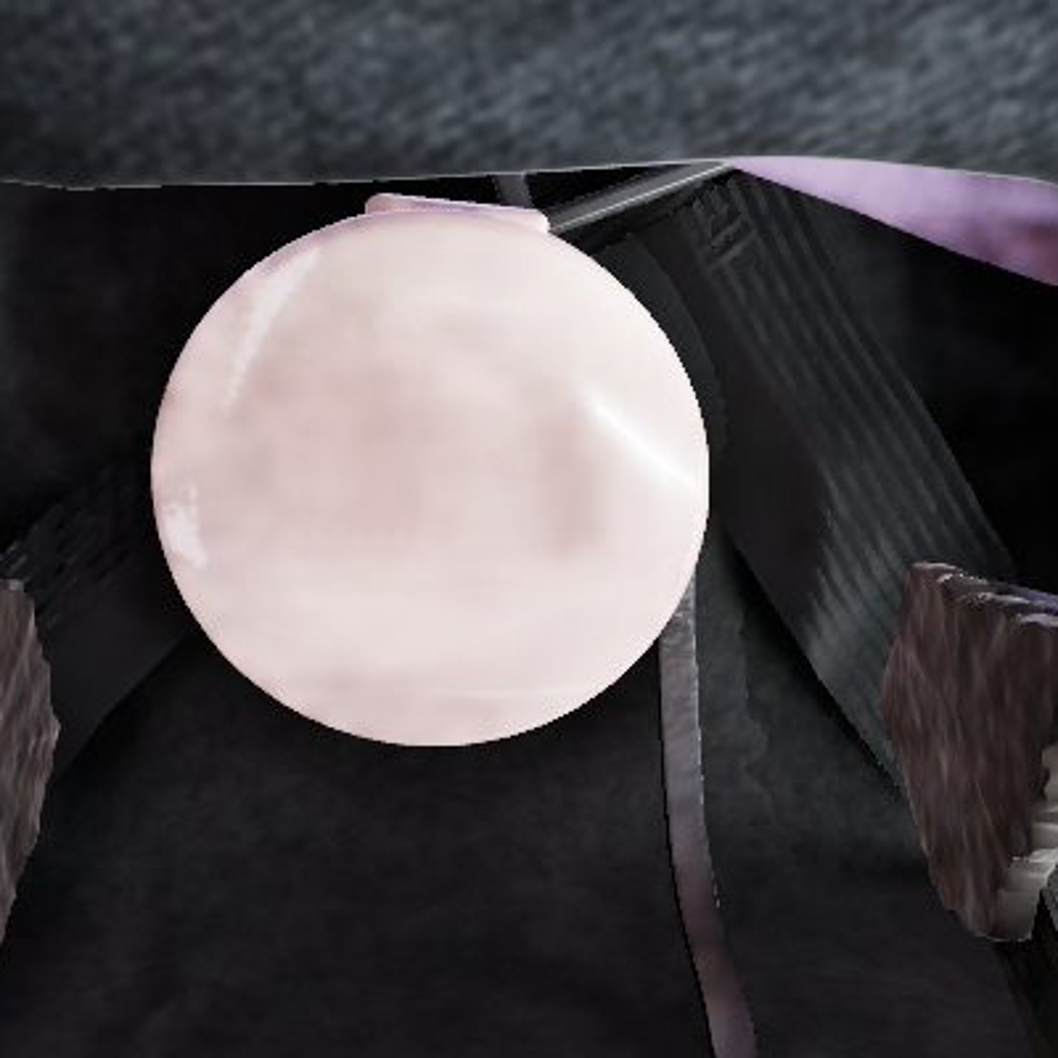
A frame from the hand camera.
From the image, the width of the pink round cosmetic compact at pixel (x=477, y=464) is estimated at 2 inches.
